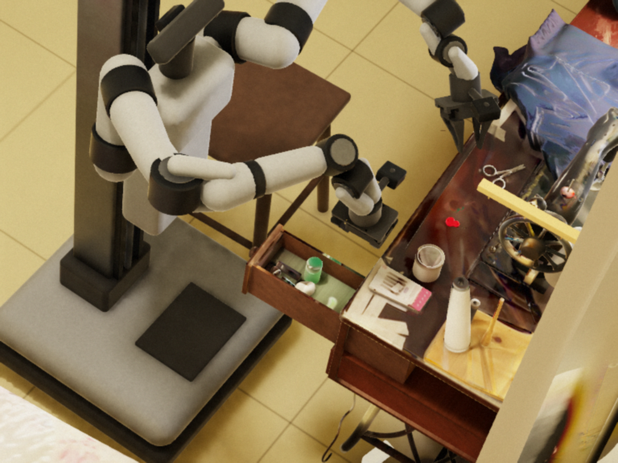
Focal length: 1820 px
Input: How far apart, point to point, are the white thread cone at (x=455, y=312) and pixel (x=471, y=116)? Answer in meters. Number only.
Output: 0.38
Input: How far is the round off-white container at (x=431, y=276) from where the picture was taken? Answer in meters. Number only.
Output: 3.29
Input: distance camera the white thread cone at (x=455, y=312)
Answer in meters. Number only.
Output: 3.16
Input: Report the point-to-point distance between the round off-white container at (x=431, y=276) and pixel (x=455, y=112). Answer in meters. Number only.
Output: 0.30
